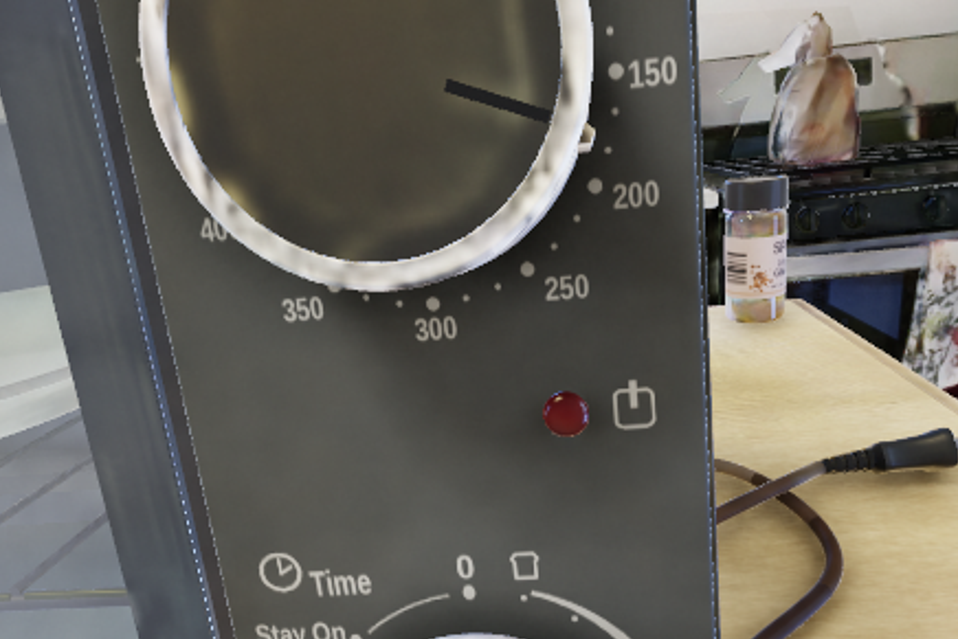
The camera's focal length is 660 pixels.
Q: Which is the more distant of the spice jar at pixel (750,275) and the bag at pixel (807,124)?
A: The bag is more distant.
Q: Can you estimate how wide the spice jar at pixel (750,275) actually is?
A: It measures about 4.2 centimeters.
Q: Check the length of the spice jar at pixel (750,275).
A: It's about 10.4 centimeters long.
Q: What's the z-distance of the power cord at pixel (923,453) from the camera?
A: It's about 26.4 centimeters away.
